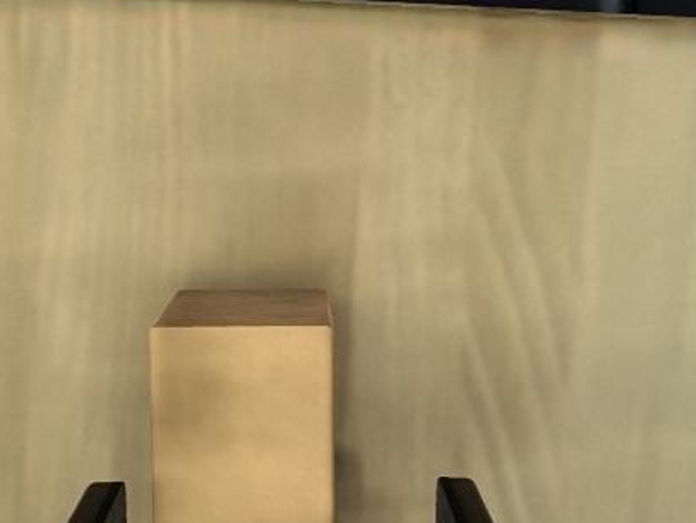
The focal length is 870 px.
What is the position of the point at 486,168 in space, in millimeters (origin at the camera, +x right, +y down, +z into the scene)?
(32, -22, 206)

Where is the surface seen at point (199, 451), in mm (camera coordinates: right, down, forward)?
(-30, 38, 174)

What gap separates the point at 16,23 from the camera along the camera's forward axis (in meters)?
0.20

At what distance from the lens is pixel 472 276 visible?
21.0 centimetres

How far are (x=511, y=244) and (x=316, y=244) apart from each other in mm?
46

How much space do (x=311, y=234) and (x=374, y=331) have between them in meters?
0.03

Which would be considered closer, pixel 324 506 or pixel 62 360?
pixel 324 506

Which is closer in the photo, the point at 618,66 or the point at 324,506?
the point at 324,506

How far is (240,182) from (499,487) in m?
0.10

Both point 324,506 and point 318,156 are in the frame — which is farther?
point 318,156

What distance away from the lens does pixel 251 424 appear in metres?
0.17

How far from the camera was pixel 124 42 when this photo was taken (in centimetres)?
19.7

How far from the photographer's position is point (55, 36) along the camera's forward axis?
0.642 ft

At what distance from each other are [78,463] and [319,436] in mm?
73

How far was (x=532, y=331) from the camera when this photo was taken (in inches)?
8.39

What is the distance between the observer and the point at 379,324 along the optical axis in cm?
21.1

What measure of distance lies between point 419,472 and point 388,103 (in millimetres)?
90

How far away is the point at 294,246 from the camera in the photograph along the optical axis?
0.21 metres

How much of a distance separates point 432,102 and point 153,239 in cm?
7.3

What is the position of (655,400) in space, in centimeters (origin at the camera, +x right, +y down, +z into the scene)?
(7.4, 3.3, 21.7)

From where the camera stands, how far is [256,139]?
0.20 meters
